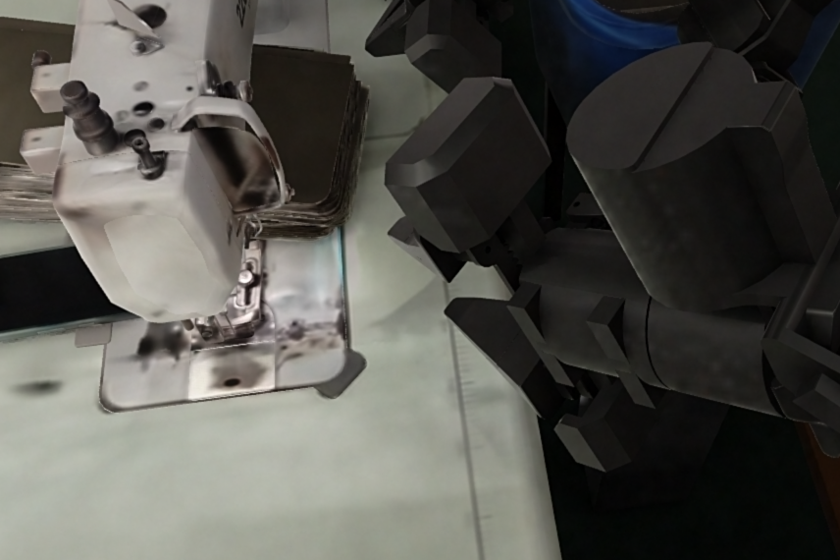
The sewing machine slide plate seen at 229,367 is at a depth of 69.2 centimetres.
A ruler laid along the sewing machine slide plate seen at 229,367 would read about 6.2 centimetres.
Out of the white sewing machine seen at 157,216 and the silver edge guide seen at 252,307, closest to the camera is the white sewing machine.
